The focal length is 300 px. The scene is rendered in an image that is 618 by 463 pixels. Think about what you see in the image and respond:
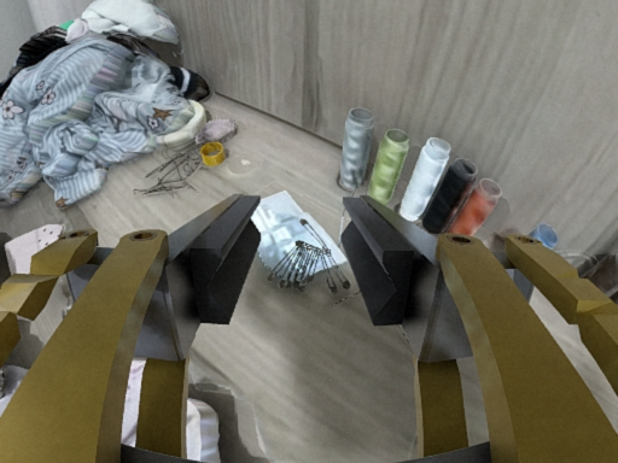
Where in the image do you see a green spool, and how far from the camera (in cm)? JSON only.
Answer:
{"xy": [391, 148], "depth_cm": 15.5}

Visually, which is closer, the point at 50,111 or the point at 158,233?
the point at 158,233

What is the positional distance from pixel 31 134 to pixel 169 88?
137mm

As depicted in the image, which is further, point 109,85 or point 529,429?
point 109,85

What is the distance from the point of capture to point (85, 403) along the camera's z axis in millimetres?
15

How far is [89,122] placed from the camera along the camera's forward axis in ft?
0.654

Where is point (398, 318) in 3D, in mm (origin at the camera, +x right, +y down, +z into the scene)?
(22, 22, 70)

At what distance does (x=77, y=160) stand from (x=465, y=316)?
0.272 m

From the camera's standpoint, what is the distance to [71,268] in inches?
1.64

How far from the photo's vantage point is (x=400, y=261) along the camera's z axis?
0.066 meters

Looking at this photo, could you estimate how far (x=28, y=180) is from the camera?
0.188 metres

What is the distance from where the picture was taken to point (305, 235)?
178 mm

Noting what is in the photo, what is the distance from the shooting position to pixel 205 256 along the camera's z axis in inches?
2.53

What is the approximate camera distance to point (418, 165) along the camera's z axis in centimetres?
15.8

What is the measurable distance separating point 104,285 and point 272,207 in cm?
15.8

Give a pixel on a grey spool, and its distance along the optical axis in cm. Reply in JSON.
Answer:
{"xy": [360, 139], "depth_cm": 16.7}

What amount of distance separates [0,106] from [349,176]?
31.9cm

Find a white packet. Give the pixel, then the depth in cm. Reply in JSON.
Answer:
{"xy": [275, 220], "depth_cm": 18.4}

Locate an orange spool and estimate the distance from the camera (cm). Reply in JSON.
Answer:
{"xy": [481, 199], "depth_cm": 13.6}

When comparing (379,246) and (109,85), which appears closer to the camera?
(379,246)

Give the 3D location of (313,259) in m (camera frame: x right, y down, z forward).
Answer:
(0.002, 0.016, 0.168)
